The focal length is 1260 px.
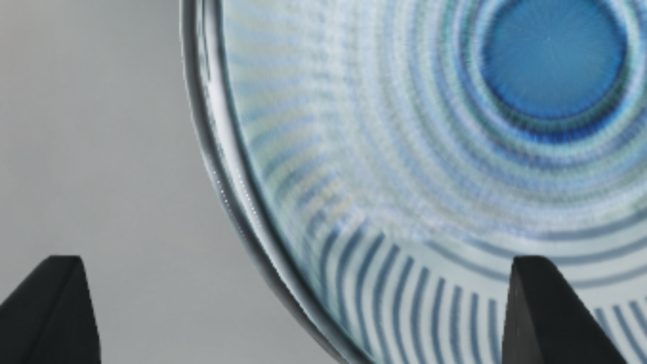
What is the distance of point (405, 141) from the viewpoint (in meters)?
0.25

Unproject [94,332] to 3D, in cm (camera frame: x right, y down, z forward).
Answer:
(-2.1, 1.4, 11.6)

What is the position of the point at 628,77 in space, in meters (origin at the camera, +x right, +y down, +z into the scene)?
(0.064, -0.022, 0.263)

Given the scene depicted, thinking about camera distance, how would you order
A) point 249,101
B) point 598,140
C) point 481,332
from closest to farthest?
point 249,101 < point 481,332 < point 598,140

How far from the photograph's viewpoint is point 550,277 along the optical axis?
0.10 m

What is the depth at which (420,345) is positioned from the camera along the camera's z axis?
222 millimetres

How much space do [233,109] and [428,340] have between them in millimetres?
66

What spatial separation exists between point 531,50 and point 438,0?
0.076 feet

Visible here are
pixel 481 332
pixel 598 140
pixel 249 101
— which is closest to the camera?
pixel 249 101

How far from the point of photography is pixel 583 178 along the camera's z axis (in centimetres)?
25.9

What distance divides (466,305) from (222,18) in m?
0.09

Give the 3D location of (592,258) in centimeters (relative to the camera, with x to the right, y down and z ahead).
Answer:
(5.5, 1.5, 25.4)

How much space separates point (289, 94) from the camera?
0.23m

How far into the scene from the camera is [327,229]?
0.751ft

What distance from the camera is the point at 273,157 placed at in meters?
0.22

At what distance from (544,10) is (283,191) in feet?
0.25

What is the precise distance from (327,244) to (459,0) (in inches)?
2.45

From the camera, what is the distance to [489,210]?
0.828ft

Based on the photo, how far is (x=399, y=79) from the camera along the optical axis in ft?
0.82

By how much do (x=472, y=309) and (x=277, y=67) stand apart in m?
0.06

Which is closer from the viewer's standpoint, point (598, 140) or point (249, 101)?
point (249, 101)

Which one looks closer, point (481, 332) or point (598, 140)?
point (481, 332)
